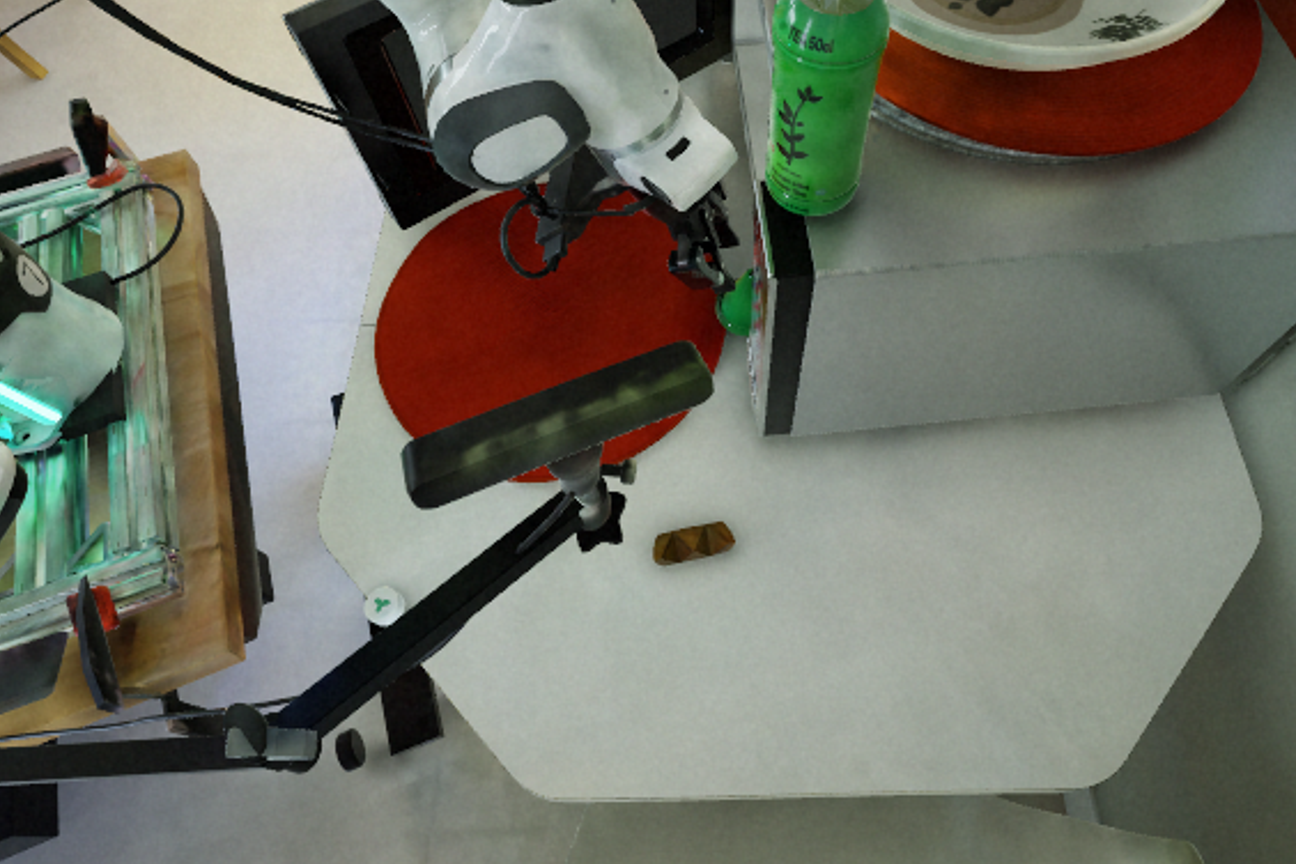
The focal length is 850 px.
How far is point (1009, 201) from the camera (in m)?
0.612
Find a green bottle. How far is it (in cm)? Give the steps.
Pixel: (807, 24)
Endpoints: (772, 64), (879, 69)
Apparent size = √((879 - 772)² + (69 - 64)²) = 107 px
Physical size ≈ 6.3 cm
Distance = focal length · physical size / apparent size = 850 · 6.3 / 107 = 50.0 cm
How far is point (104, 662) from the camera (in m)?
0.650
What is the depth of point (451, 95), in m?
0.589
